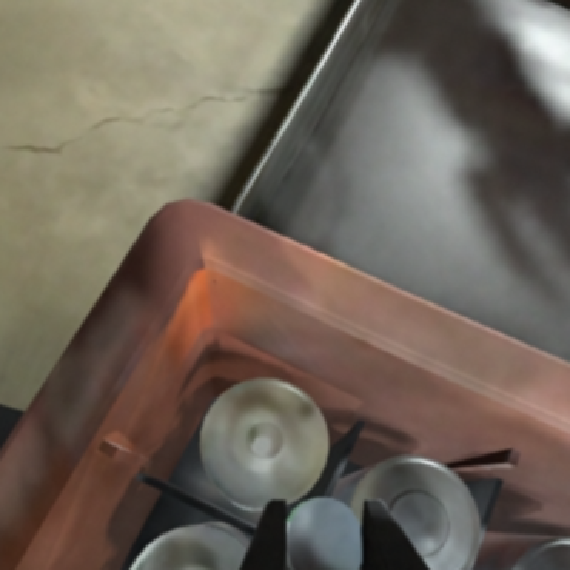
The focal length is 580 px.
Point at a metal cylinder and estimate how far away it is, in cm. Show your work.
Location: (282, 438)
Edge pixels: (218, 489), (311, 397)
Apparent size = √((311 − 218)² + (489 − 397)²) = 131 px
True size ≈ 3.3 cm
Depth = focal length × true size ÷ apparent size = 580 × 3.3 ÷ 131 = 14.6 cm
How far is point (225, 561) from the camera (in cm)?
14.0
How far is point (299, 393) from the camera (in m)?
0.155
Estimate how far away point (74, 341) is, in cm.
12.6
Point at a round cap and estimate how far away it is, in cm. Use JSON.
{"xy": [325, 566], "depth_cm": 10.3}
